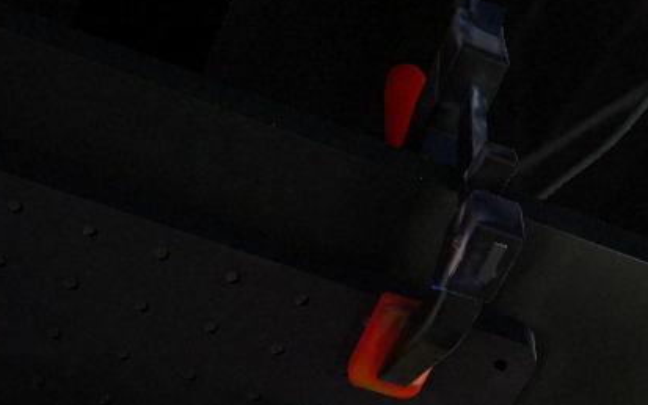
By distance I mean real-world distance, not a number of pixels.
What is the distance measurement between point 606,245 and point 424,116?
3.32 inches

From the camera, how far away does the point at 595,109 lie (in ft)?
4.65

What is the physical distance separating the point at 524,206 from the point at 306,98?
1036 mm

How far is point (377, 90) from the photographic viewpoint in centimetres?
142.3

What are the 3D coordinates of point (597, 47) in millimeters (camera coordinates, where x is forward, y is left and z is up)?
(1368, -318, 180)

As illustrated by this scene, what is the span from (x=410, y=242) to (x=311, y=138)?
0.05 m

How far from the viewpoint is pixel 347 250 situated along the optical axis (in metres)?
0.42

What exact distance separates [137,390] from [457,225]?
0.15 m

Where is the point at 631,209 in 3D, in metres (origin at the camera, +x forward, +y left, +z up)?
(1.502, -0.392, -0.009)

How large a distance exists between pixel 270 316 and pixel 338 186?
5.5 cm

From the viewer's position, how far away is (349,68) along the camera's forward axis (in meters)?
1.41

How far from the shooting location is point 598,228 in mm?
419

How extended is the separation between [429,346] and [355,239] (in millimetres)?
52

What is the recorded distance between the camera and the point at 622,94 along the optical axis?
140.3 cm

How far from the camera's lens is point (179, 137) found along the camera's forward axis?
0.40 m

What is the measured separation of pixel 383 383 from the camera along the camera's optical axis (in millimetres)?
426

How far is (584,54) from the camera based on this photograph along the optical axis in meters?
1.37

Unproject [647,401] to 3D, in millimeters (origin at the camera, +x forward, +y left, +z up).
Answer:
(453, -123, -76)
